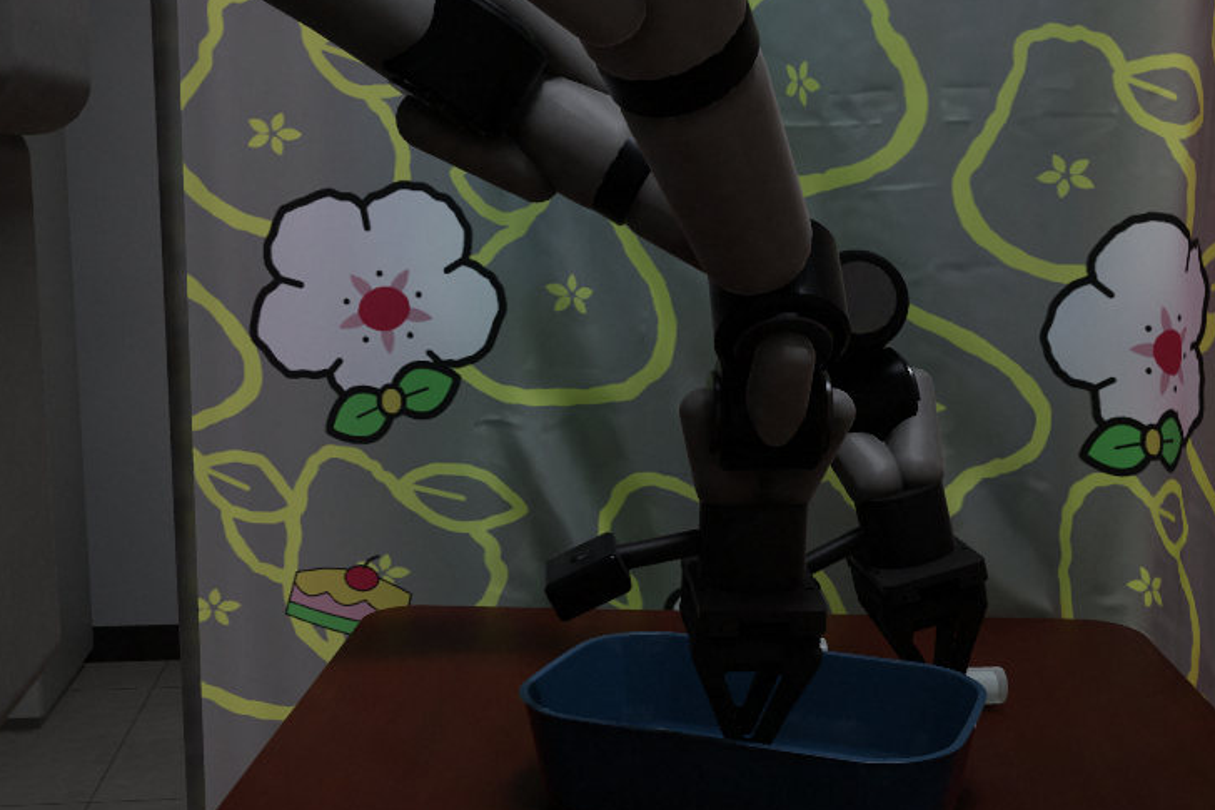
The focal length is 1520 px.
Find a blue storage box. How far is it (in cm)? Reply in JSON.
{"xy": [873, 754], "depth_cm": 88.9}
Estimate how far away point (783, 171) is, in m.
0.638
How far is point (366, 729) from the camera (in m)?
0.942
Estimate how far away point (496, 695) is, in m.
1.005
